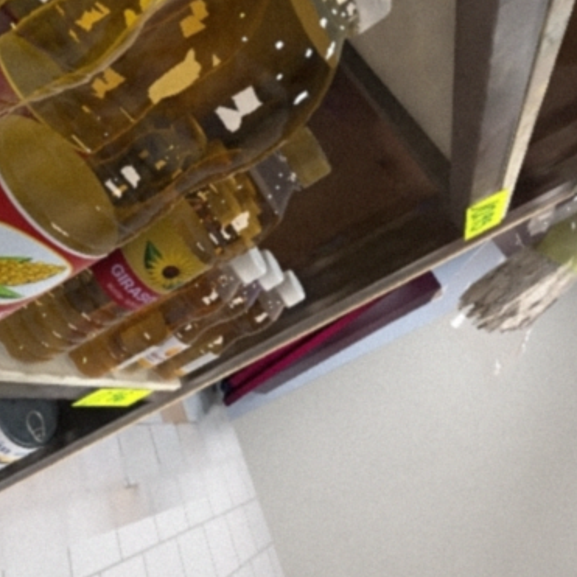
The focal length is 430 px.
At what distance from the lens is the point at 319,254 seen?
18.11 inches

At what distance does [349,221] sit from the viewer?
1.502 ft

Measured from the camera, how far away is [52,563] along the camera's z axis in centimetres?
112.3

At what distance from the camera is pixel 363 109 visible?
1.577 feet

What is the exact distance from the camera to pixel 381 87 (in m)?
0.42

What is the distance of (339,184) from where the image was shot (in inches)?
18.50

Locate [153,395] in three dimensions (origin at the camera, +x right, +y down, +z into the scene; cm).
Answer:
(-14.0, 9.5, 43.1)

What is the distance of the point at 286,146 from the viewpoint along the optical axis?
22.5 centimetres

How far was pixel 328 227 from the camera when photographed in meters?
0.46

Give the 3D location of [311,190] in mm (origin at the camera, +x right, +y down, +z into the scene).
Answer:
(20, -123, 478)

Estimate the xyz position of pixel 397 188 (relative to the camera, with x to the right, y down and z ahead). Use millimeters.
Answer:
(107, -115, 450)

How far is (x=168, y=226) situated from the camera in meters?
0.22
